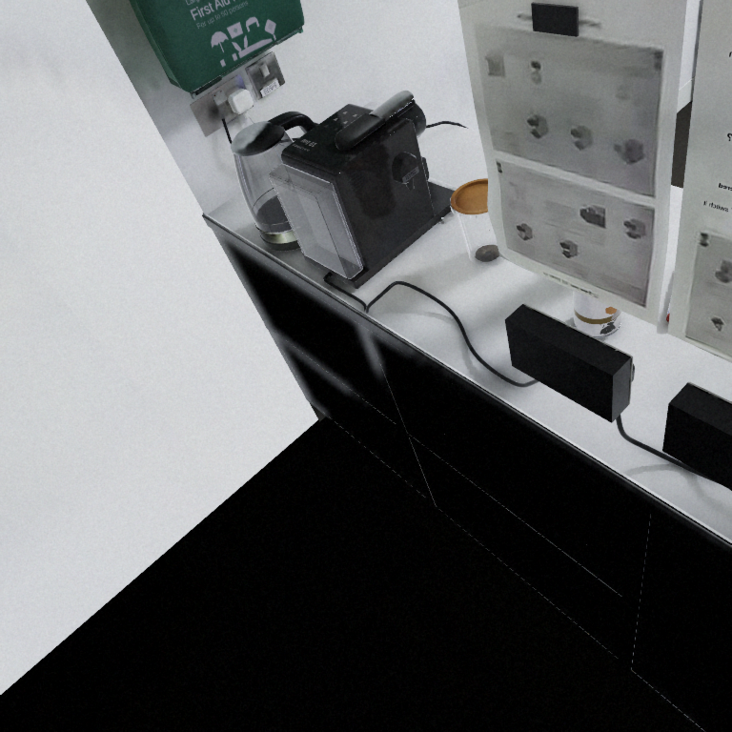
Question: Does the black coffee machine at 376,201 sit beyond the 260 centimeters mark from the camera?
A) No B) Yes
Answer: A

Question: The water tank at 299,193 and the black coffee machine at 376,201: distance?
A) 14.2 centimeters B) 7.9 centimeters
Answer: A

Question: What's the range from the camera to the paper notice at 583,99?
A) 218.6 centimeters B) 49.0 centimeters C) 461.6 centimeters D) 103.5 centimeters
Answer: B

